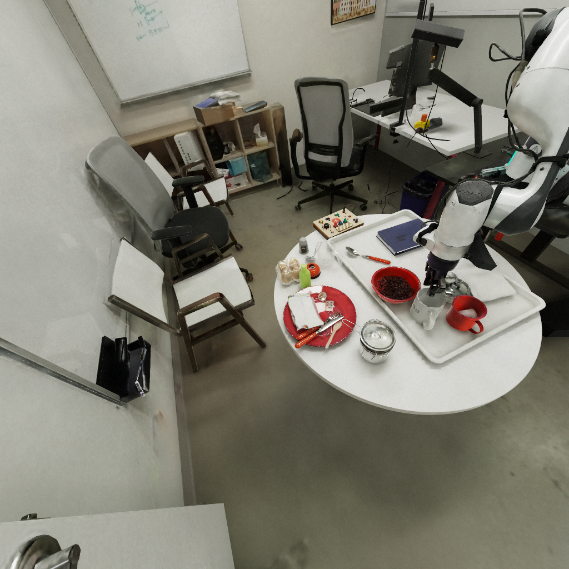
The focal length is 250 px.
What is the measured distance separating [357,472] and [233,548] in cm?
62.7

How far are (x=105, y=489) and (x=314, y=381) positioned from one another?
1.025m

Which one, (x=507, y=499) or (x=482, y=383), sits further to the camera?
(x=507, y=499)

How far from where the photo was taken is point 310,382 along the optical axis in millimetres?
1479

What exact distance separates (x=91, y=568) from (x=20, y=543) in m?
0.169

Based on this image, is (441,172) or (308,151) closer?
(441,172)

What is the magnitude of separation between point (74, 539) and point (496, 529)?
1.458 metres

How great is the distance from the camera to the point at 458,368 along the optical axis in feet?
2.398

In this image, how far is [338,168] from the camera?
2063 millimetres

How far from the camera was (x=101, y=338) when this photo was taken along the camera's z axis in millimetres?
959

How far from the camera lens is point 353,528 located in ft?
3.497

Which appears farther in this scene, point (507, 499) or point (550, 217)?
point (507, 499)

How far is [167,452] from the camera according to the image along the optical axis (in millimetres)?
1133

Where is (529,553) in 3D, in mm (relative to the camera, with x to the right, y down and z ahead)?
(942, 1036, 960)

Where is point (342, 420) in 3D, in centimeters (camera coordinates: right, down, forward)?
(31.0, 72.5, 133.1)

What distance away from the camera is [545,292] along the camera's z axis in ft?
5.452

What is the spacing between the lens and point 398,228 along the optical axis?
1.109 meters
